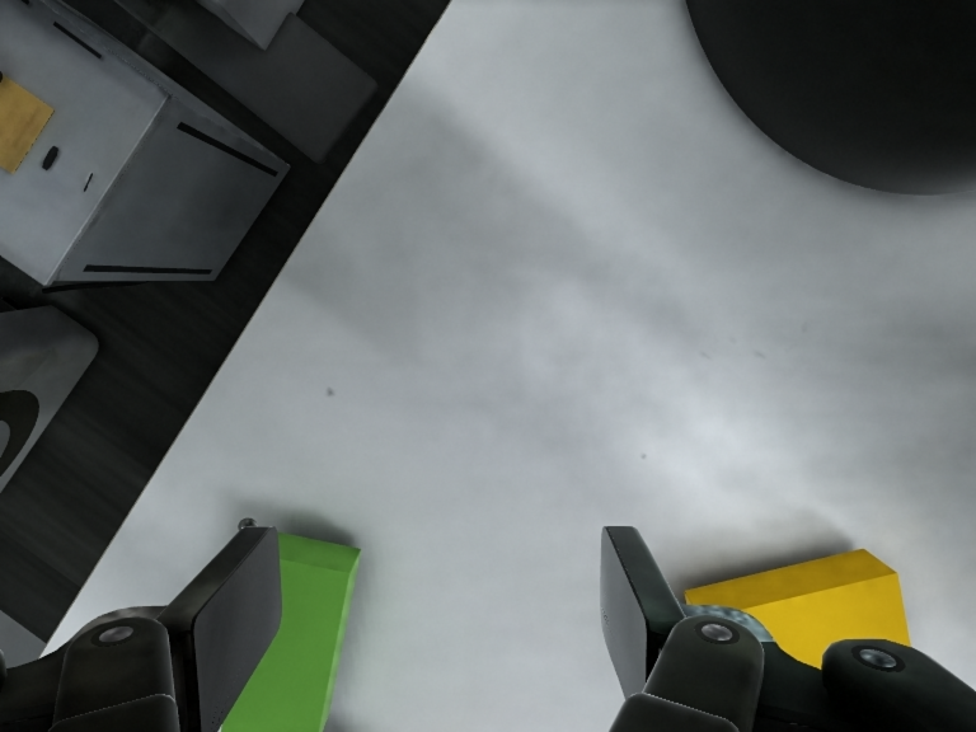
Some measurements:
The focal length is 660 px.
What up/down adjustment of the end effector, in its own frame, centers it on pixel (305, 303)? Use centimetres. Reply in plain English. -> For the arm to point straight at pixel (305, 303), its up/down shift in the gripper's own frame is 4.9 cm up.
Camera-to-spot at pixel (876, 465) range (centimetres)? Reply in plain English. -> 22.9 cm, roughly.
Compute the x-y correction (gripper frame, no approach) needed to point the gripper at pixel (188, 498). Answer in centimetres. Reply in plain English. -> Move the gripper 9.6 cm to the left and 1.9 cm down.
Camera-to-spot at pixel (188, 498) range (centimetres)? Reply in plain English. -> 23.1 cm, roughly.
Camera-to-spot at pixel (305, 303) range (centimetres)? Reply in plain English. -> 22.2 cm, roughly.
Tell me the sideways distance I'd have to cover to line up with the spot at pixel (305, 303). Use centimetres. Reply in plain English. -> Something like 5.2 cm to the left.
